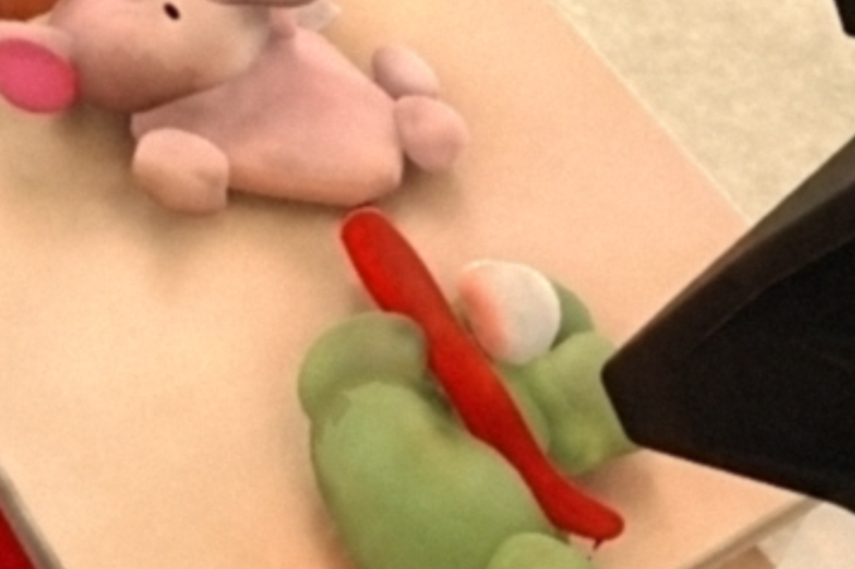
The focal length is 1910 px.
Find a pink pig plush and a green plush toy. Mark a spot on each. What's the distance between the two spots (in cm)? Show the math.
Pink pig plush: at (217, 80), depth ≈ 32.6 cm
Green plush toy: at (438, 531), depth ≈ 28.0 cm
Offset in the image plane ≈ 7.8 cm
Depth offset = 32.6 - 28.0 = 4.6 cm
Total distance = sqrt(offset in the image plane^2 + depth offset^2) = sqrt(7.8^2 + 4.6^2) = 9.1 cm
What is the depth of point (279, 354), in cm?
32.2
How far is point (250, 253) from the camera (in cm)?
33.2
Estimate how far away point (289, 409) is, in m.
0.32
